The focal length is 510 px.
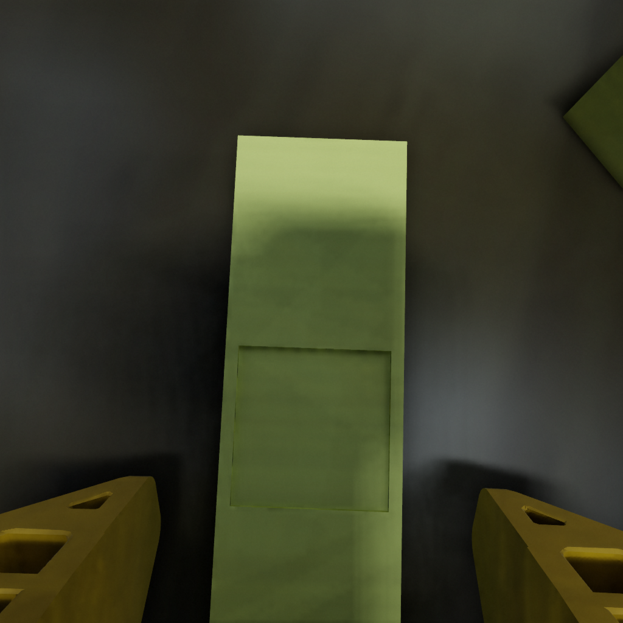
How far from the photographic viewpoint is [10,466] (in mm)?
111

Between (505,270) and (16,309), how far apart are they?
0.367 feet

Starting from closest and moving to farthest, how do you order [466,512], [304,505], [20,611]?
[20,611] → [304,505] → [466,512]

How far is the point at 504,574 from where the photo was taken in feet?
0.256

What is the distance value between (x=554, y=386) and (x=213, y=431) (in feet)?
0.250

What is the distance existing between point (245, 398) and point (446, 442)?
0.051 metres

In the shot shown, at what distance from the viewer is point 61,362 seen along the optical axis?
0.114 m

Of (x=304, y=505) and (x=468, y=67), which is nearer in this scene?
(x=304, y=505)

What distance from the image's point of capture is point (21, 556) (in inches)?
2.83

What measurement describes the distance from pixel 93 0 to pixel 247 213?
8.2 centimetres

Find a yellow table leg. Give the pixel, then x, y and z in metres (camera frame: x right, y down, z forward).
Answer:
[302,212], at (-0.002, -0.017, 0.087)

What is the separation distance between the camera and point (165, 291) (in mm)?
116

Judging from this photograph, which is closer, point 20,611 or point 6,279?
point 20,611

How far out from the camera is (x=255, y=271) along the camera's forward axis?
0.086 meters

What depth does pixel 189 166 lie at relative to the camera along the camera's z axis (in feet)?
0.392

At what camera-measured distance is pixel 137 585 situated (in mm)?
84

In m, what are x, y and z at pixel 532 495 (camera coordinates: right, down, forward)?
(0.048, 0.040, 0.110)

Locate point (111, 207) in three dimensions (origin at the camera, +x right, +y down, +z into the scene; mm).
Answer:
(-47, -24, 118)
